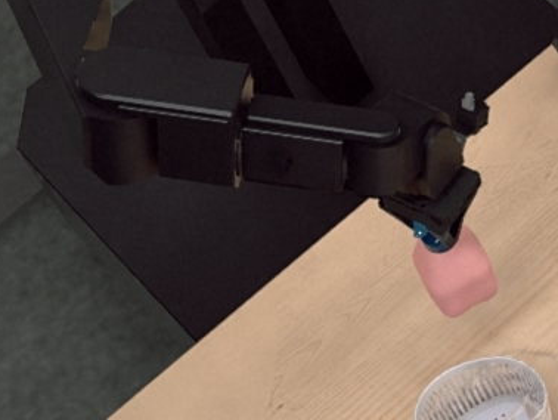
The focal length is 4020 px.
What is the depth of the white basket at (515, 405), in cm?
422.1
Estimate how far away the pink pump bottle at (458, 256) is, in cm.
413.7
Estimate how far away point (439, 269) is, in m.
4.112
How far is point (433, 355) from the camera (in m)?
4.328
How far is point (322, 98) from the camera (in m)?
4.984
